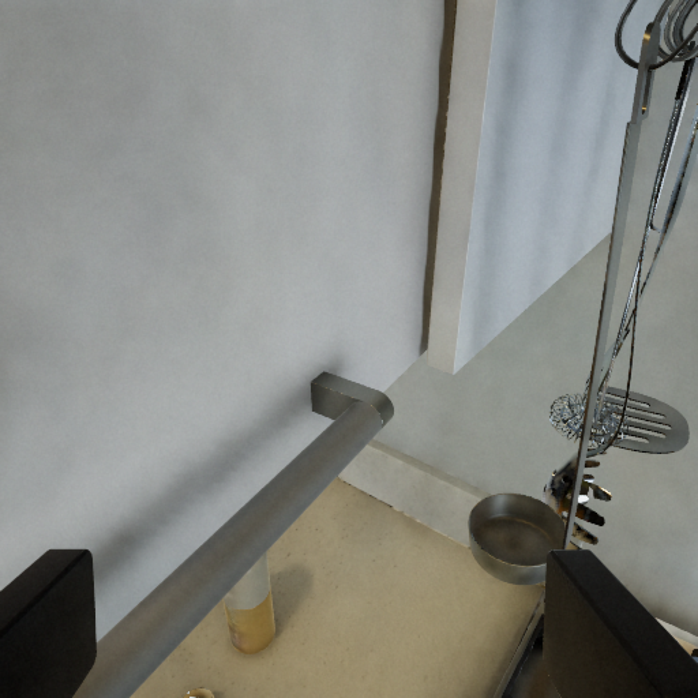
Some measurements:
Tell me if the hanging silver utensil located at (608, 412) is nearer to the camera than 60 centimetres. Yes.
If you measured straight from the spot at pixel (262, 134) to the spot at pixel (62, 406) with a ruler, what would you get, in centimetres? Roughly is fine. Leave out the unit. 10
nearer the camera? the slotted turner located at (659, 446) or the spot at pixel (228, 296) spot at pixel (228, 296)
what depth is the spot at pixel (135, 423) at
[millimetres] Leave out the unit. 166
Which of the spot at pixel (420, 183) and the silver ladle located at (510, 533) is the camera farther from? silver ladle located at (510, 533)
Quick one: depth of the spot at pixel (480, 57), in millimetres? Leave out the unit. 247
